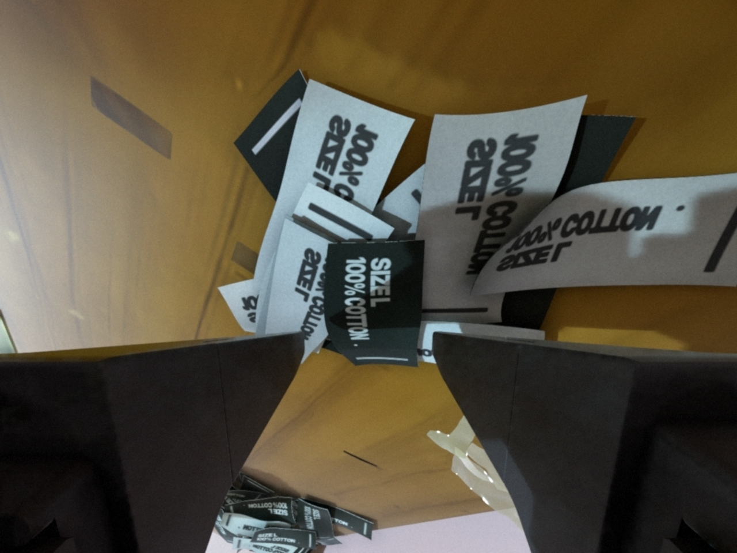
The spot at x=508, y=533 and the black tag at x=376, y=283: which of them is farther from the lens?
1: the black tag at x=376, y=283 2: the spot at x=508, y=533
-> 2
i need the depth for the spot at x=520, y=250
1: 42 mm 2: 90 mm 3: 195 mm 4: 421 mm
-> 2
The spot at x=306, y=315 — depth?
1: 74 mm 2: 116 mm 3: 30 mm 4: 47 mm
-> 2
